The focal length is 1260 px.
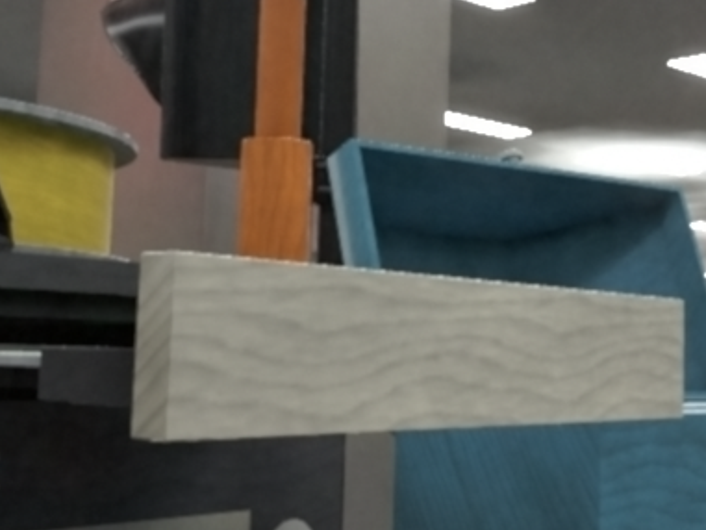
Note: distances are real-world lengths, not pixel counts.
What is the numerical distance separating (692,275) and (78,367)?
1.496 ft

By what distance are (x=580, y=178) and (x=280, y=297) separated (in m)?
0.408

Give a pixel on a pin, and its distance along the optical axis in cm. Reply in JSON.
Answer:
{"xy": [275, 110], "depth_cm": 40.5}

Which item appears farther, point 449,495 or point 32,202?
point 449,495

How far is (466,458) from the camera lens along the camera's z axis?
434mm

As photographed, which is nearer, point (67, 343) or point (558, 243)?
point (67, 343)

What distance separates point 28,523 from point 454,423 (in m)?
0.150

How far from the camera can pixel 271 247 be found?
398 mm

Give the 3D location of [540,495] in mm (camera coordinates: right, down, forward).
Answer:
(60, 74, 400)

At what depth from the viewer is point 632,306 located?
0.855ft

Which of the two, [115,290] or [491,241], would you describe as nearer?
[115,290]

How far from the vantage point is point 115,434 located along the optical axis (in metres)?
0.344

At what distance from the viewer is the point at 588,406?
0.248 m

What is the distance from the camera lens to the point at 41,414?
328mm

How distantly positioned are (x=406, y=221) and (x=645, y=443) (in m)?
0.229

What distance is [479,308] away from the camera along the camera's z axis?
0.735 feet

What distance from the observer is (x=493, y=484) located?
1.379 ft

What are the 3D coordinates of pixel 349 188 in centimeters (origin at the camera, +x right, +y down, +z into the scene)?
(-0.1, -3.1, 50.9)
